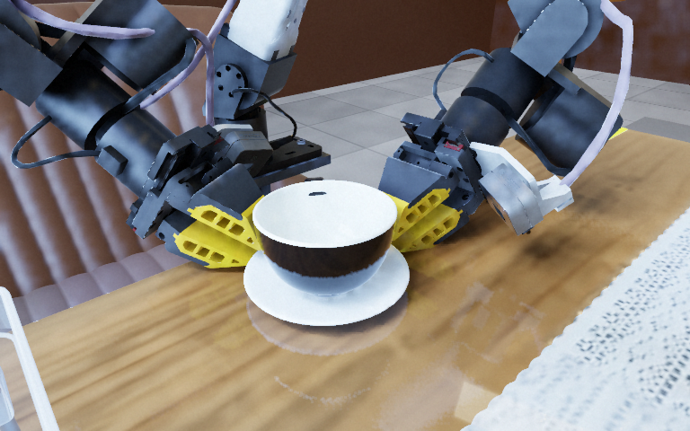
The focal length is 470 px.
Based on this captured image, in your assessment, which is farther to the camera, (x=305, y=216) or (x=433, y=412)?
(x=305, y=216)

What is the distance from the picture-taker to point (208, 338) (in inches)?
12.65

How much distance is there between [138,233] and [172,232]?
3.0cm

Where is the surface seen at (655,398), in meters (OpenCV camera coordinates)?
(0.183, 0.108, 0.275)

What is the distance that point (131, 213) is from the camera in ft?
1.225

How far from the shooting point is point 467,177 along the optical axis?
0.384m

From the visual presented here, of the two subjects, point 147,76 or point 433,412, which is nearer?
point 433,412

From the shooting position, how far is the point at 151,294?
0.365m

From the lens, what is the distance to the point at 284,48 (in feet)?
1.596

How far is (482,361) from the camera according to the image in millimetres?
301

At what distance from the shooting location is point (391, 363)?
0.301 m

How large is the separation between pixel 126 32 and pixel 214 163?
0.114 m

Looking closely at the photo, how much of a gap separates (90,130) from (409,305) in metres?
0.272

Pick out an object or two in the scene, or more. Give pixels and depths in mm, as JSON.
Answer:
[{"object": "cup", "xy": [322, 240], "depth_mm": 391}]

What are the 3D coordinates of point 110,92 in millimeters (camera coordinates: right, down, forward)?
(-179, -94, 357)

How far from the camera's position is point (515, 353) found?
12.10 inches

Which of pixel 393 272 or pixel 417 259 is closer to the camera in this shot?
pixel 393 272

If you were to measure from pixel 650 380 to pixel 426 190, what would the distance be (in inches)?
7.55
